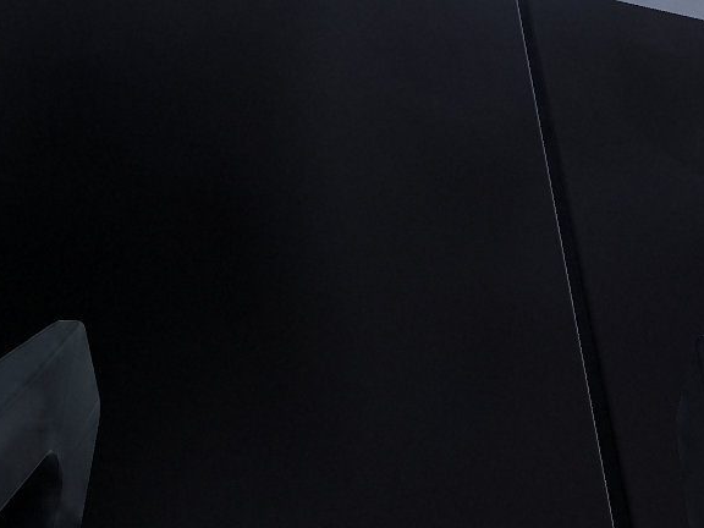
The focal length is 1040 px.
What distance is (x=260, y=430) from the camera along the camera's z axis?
1.159ft

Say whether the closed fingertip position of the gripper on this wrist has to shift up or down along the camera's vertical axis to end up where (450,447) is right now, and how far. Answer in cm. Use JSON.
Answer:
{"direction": "down", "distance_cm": 5.2}

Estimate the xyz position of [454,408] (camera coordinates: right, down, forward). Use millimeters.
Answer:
(37, 53, 381)

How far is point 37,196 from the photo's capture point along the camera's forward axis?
1.420ft

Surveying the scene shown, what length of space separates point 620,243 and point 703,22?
346mm

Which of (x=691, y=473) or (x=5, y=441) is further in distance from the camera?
(x=691, y=473)

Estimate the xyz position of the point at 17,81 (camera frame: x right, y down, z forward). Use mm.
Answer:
(-160, -87, 502)

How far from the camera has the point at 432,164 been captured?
520 mm

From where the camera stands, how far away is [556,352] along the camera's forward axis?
0.42 metres

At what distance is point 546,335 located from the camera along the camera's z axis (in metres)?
0.43

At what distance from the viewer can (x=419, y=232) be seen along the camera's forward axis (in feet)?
1.54

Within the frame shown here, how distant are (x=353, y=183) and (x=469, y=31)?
0.721 ft

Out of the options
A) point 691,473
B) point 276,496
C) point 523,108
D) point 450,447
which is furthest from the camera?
point 523,108

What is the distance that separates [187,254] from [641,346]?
19.2cm

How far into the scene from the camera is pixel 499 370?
0.40 m

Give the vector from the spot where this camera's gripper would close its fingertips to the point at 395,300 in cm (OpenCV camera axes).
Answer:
(1.4, 0.3, 30.7)

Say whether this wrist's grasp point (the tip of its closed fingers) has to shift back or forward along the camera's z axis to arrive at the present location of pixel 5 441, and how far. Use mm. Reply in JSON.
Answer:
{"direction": "back", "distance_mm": 25}

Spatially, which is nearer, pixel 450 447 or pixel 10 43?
pixel 450 447

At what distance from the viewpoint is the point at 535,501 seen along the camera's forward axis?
352 millimetres

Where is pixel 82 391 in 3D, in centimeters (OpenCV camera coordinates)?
(-3.0, 1.4, 11.6)

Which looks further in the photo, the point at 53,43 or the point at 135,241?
the point at 53,43

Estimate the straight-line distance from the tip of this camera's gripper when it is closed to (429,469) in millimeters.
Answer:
244

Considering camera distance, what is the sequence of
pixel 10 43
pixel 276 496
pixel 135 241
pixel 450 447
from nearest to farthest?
1. pixel 276 496
2. pixel 450 447
3. pixel 135 241
4. pixel 10 43

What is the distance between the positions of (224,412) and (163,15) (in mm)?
310

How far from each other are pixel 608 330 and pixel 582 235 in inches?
2.78

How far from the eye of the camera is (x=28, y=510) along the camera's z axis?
0.351ft

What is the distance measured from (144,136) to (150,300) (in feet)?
0.39
